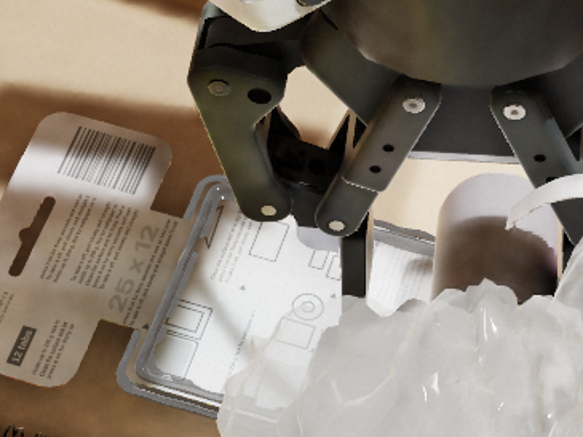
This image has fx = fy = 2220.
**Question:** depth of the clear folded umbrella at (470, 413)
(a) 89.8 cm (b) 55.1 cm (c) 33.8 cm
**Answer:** (b) 55.1 cm

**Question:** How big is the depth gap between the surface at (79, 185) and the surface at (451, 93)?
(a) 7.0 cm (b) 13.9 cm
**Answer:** (b) 13.9 cm

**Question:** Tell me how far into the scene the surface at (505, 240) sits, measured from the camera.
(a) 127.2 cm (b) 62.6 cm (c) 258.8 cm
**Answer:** (b) 62.6 cm

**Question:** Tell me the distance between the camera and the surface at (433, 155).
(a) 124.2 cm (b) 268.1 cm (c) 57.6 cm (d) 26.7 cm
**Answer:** (c) 57.6 cm

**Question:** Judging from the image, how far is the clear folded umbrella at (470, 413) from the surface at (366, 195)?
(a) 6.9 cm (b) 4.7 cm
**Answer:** (a) 6.9 cm

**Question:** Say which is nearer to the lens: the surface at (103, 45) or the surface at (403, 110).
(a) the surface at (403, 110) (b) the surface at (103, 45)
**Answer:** (a) the surface at (403, 110)

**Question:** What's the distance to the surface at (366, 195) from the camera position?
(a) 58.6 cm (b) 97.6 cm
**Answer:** (a) 58.6 cm

